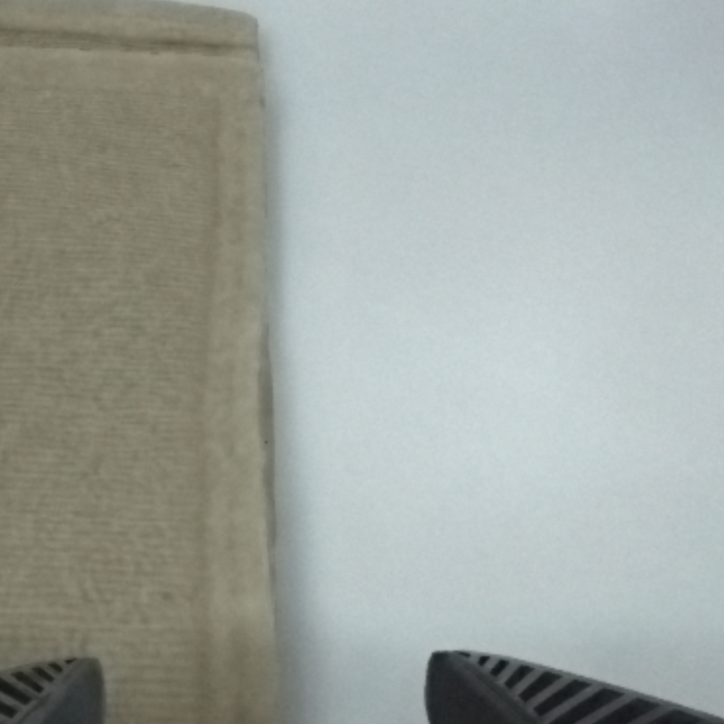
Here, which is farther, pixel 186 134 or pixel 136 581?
pixel 186 134

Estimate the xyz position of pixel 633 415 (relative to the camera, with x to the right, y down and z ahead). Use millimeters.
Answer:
(59, 13, 210)

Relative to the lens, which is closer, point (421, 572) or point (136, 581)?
point (136, 581)

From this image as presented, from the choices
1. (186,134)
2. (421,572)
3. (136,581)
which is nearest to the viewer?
(136,581)

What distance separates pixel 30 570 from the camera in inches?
5.88

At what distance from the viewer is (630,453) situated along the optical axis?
0.20 meters

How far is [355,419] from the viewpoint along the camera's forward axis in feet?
0.64

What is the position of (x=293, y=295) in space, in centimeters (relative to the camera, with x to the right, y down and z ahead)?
(-1.7, -1.5, 21.4)

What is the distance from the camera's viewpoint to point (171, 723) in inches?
5.40

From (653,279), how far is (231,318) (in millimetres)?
108

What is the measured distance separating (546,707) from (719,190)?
0.659 ft

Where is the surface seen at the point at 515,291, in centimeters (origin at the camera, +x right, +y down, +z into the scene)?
(3.6, -1.6, 22.7)

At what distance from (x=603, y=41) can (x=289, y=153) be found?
0.368ft

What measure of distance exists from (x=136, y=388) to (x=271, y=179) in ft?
0.26

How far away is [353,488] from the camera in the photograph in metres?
0.18

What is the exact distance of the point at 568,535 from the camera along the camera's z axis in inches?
7.37

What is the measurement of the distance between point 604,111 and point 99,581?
200 millimetres

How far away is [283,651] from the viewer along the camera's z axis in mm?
160

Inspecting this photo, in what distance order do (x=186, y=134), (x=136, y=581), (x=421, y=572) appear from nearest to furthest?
1. (x=136, y=581)
2. (x=421, y=572)
3. (x=186, y=134)

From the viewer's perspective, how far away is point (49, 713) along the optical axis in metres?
0.09

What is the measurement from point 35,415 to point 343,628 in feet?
0.24

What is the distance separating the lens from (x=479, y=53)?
28.4 centimetres
